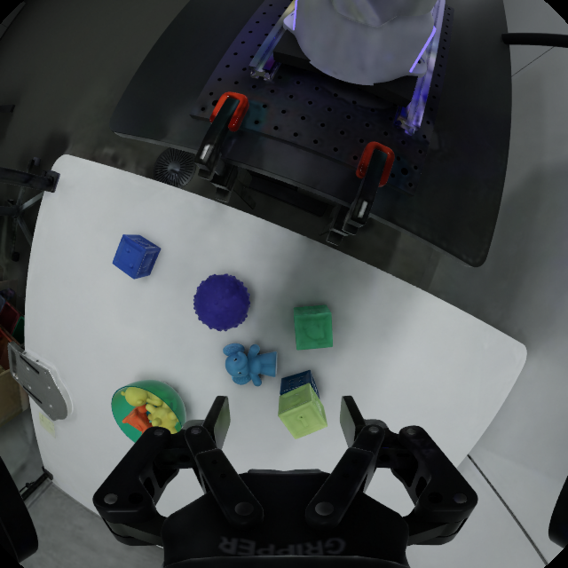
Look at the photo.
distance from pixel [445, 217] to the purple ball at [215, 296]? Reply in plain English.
That's roughly 32.7 cm.
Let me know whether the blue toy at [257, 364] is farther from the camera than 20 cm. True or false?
True.
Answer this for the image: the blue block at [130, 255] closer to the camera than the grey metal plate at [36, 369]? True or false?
True.
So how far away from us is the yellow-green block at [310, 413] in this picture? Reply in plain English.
34.1 cm.
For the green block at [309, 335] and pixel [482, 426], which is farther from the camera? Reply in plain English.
The farther one is pixel [482, 426].
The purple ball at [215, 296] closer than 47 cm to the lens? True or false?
True.
